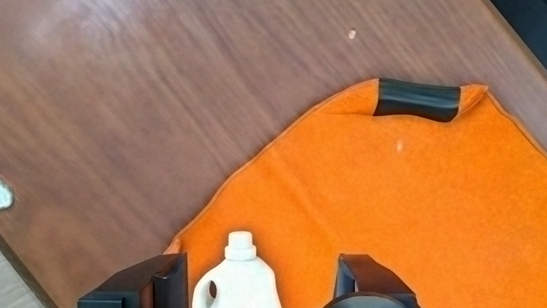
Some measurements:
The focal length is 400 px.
Query: The surface at (x=31, y=83): how do the jaws need to move on all three axes to get there?
a) left: 159 millimeters, down: 97 millimeters and forward: 116 millimeters b) right: 159 millimeters, down: 97 millimeters and forward: 116 millimeters c) left: 159 millimeters, up: 97 millimeters and forward: 116 millimeters d) right: 159 millimeters, up: 97 millimeters and forward: 116 millimeters
Result: c)
Query: How far past the fingertips, in the pointing direction, is the surface at (x=1, y=155)?
a) 117 millimeters b) 213 millimeters
Result: a)
Query: Need to know: does aligning with the surface at (x=1, y=155) require a leftward move of the jaws?
a) No b) Yes
Result: b)
Query: how much up/down does the arm need to go, in the gripper's own frame, to face the surface at (x=1, y=155) straight on
a) up: 49 millimeters b) down: 49 millimeters
Result: a)
